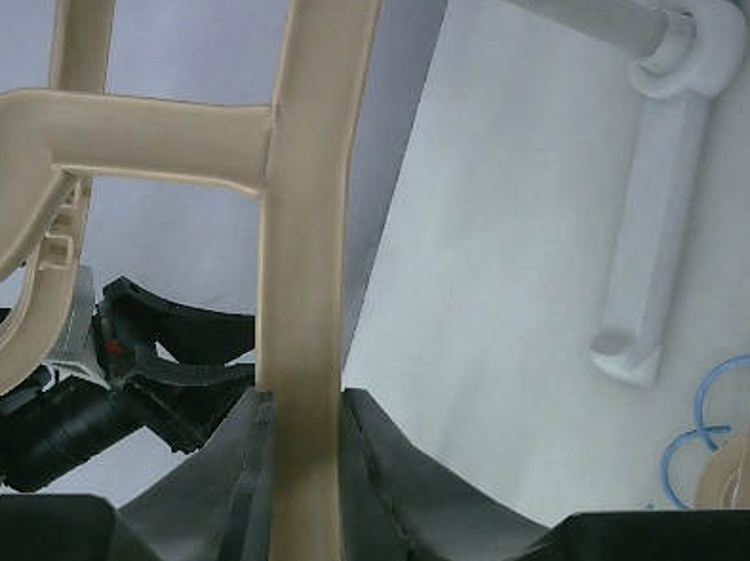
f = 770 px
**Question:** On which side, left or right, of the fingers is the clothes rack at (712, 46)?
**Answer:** right

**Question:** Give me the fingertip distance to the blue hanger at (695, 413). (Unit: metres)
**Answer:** 0.304 metres

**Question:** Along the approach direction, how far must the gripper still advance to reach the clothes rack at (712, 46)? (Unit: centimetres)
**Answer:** 28.9 centimetres

